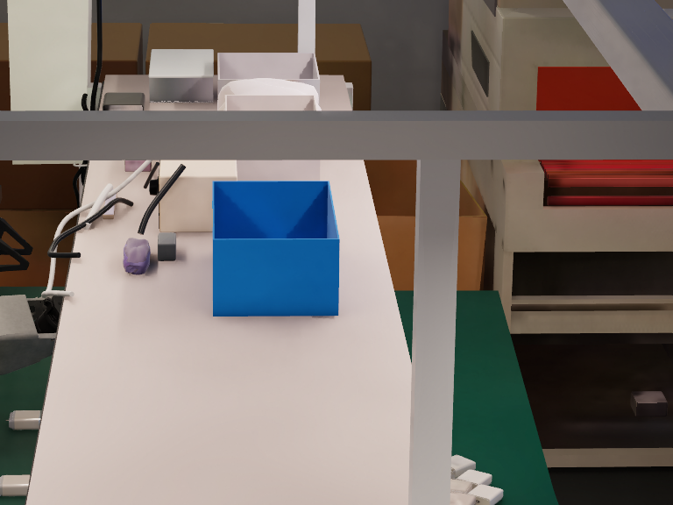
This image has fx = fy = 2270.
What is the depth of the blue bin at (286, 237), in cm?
288.3
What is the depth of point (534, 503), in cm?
337.6
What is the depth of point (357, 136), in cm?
168.2
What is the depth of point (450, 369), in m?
1.74
